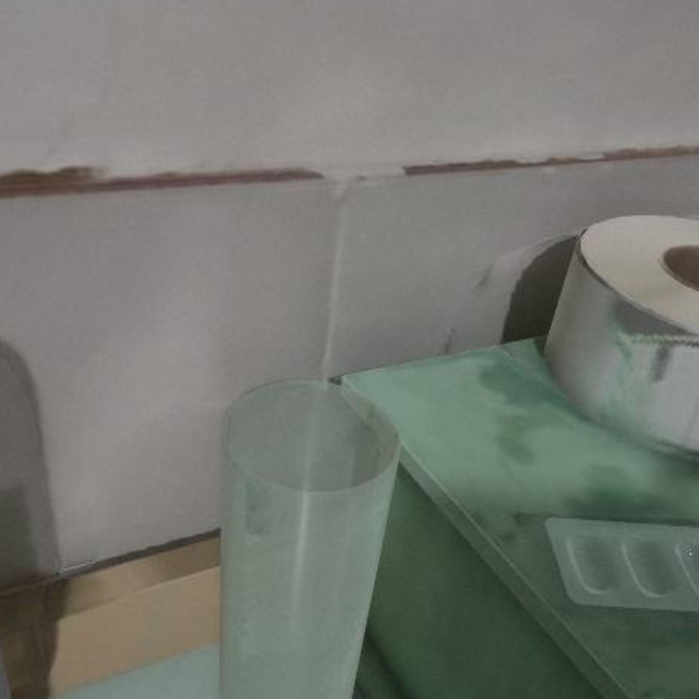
the translucent cylinder at [300, 485] rearward offset from point [575, 507] (centimeters)	5
depth of point [522, 528] (centimeters)	20
point [555, 675] distance from viewpoint (centimeters)	20
depth reading for point [115, 677] (centimeters)	28
depth at point [398, 583] (centimeters)	27
point [680, 266] observed depth (centimeters)	28
point [623, 683] distance from viewpoint (centimeters)	17
